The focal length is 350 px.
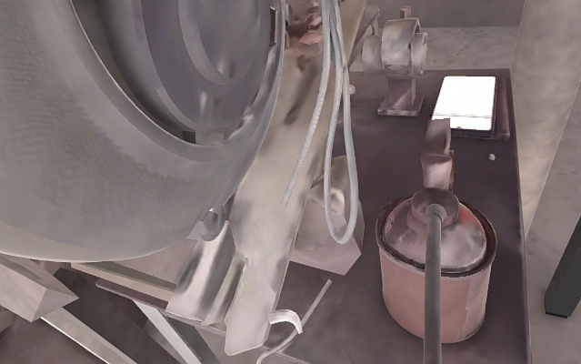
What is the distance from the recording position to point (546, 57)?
1.918ft

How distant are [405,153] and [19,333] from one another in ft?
3.48

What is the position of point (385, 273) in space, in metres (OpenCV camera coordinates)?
(0.067, 0.064, 0.244)

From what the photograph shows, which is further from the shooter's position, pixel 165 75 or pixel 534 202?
pixel 534 202

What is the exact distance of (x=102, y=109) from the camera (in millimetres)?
90

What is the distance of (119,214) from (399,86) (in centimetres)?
44.9

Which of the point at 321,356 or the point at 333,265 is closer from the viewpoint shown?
the point at 321,356

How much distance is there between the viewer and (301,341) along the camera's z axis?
26.4 cm

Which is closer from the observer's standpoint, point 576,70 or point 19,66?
point 19,66

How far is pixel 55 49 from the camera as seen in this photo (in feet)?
0.26

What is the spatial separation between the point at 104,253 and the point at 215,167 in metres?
0.05

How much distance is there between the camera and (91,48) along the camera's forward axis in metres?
0.08

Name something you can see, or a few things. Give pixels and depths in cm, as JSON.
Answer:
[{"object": "mobile phone", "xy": [460, 99], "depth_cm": 48.4}, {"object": "grey metal pipe fitting", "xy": [395, 65], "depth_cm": 44.3}]

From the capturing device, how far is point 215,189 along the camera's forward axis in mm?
142

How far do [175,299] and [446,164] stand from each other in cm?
18.4

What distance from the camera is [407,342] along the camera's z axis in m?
0.25

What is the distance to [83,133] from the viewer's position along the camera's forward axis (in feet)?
0.29

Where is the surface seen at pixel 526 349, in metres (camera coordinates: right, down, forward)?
(0.157, 0.112, 0.232)
